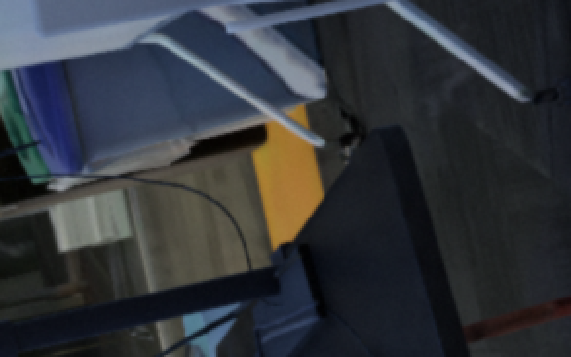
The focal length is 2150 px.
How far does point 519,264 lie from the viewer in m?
3.941

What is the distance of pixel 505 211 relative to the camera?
3955 mm

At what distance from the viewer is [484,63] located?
134.62 inches

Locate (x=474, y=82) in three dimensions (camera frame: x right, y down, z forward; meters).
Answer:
(0.346, -0.174, 3.979)

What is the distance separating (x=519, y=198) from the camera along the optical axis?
152.50 inches

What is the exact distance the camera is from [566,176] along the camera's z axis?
3.641 m

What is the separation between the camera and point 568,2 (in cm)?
348.8

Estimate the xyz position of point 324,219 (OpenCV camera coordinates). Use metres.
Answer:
(0.041, 0.043, 2.274)

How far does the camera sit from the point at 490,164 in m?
3.985

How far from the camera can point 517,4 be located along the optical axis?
145.66 inches

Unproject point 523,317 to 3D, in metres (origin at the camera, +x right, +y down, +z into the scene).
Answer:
(0.392, 0.229, 3.573)

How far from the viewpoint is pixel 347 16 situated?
4.656m

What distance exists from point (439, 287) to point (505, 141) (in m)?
1.914
